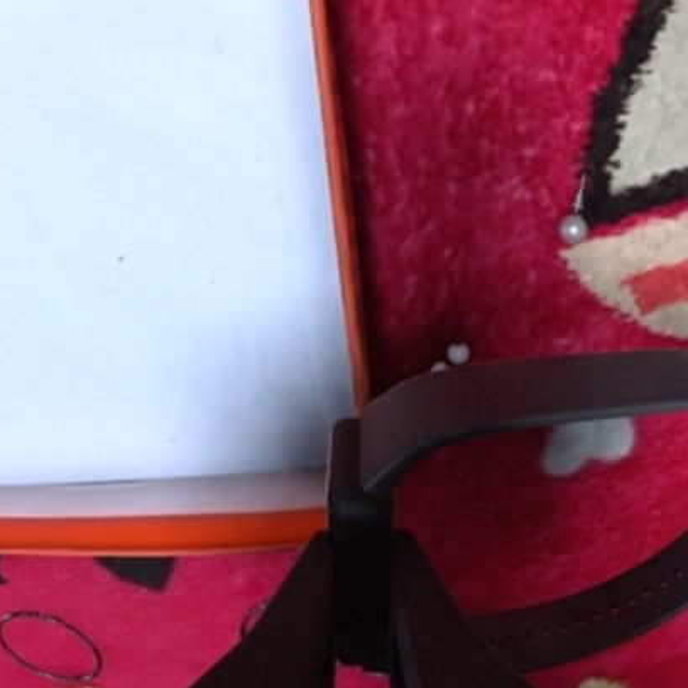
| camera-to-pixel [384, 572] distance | 96 mm. |
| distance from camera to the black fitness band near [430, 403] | 96 mm. |
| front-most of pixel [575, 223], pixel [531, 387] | Pixel [531, 387]. |
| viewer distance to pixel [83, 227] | 160 mm. |
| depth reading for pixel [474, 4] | 139 mm. |
